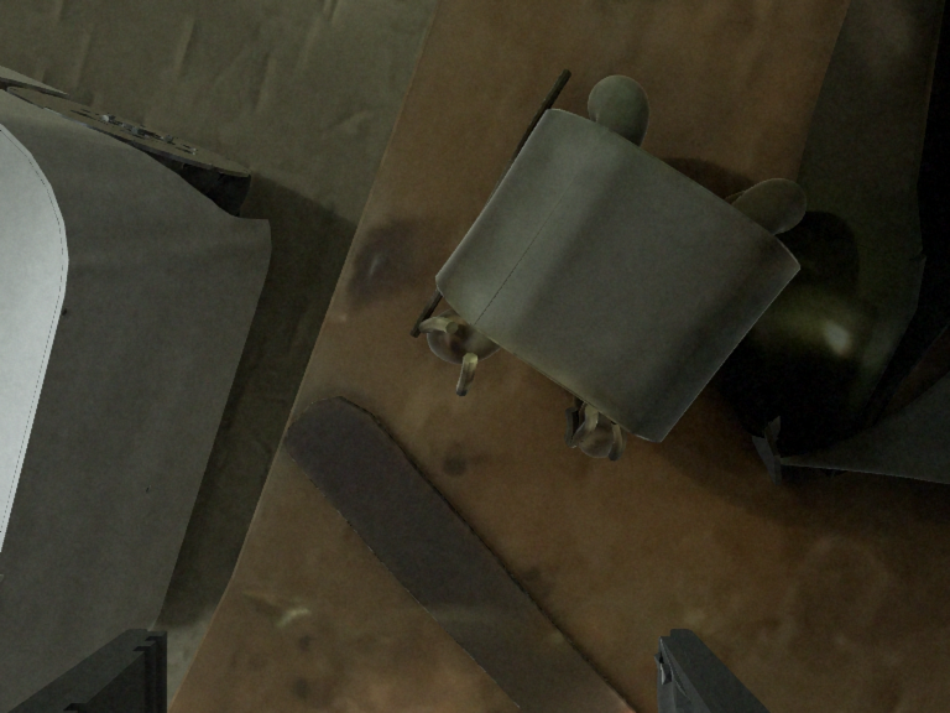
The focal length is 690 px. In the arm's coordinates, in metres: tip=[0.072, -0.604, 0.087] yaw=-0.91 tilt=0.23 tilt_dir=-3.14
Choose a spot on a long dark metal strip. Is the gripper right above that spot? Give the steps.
Long dark metal strip: pixel (447, 552)
Going straight down, the gripper lands at: (477, 491)
Offset right in the picture ~ -0.009 m
Offset up in the picture ~ -0.018 m
Picture right, in the arm's axes = (cos(yaw), sin(yaw)) = (cos(-0.91), sin(-0.91)) = (0.614, -0.790)
Picture up, in the arm's axes = (-sin(yaw), cos(yaw)) = (0.790, 0.614)
Move = offset right * picture right + offset up * picture up = -0.009 * (0.614, -0.790) + (-0.018) * (0.790, 0.614) = (-0.020, -0.004) m
Target = tip + move = (0.072, -0.604) + (-0.020, -0.004) = (0.052, -0.608) m
Distance to move = sqrt((-0.020)**2 + (-0.004)**2) = 0.02040 m
Lined up (within 0.02 m)? 0.02040 >= 0.02, so no
